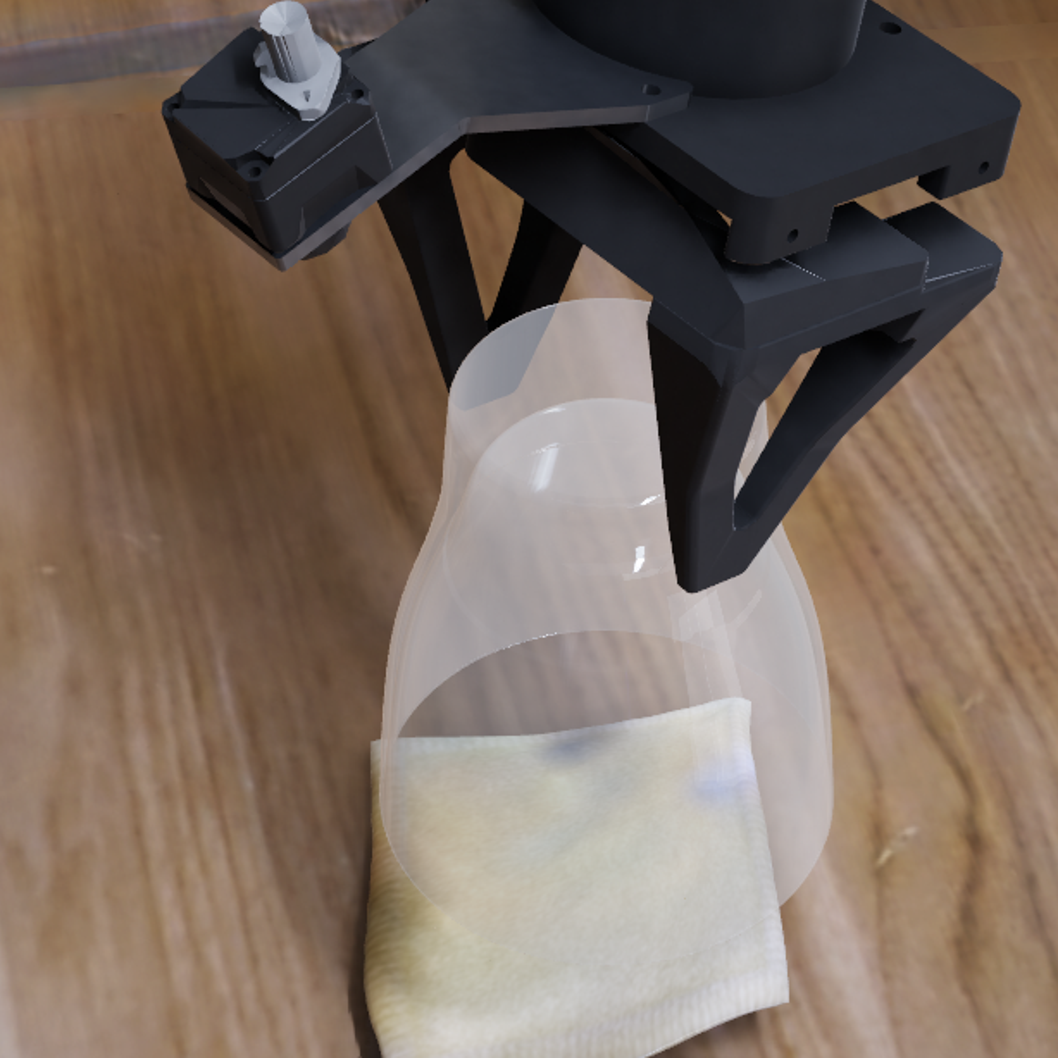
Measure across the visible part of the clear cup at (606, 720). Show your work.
Physical span ≈ 12.8 cm
Endpoints: (606, 298), (606, 966)
Span in pixels = 966 - 298 = 668 px
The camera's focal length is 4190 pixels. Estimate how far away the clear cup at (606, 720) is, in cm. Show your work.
Distance from the camera = focal length × physical span / span in pixels = 4190 × 12.8 / 668 = 80.3 cm
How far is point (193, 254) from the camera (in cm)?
102.8
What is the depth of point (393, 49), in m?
0.685
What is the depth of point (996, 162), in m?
0.705
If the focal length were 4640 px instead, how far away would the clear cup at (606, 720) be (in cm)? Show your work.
Distance from the camera = focal length × physical span / span in pixels = 4640 × 12.8 / 668 = 88.9 cm
